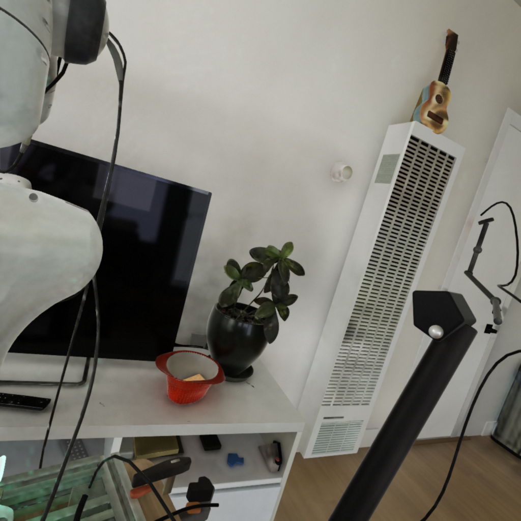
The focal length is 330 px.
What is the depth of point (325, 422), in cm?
161.5
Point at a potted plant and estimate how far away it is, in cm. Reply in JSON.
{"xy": [228, 342], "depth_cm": 109.8}
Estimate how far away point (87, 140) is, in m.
1.068
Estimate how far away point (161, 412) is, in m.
0.902
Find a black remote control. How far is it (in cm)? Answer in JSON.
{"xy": [44, 403], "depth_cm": 79.1}
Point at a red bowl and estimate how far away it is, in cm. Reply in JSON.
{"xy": [184, 366], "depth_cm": 108.1}
